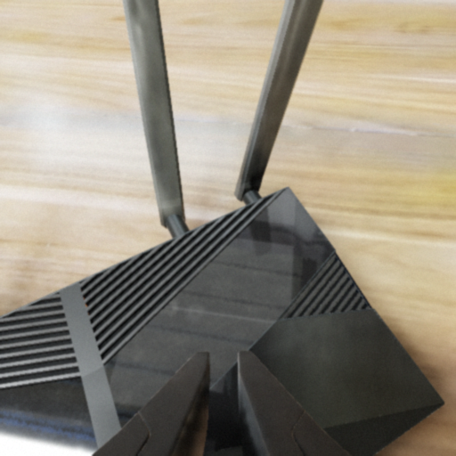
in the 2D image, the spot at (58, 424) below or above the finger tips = Below
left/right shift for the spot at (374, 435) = 0.062 m right
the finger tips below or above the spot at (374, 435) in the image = Above
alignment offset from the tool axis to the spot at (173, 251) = 0.028 m left, then 0.016 m up
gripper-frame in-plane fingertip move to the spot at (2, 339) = 0.103 m left, then 0.018 m down
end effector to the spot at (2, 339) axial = 0.046 m
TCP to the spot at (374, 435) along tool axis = 0.024 m
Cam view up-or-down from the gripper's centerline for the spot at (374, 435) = Down
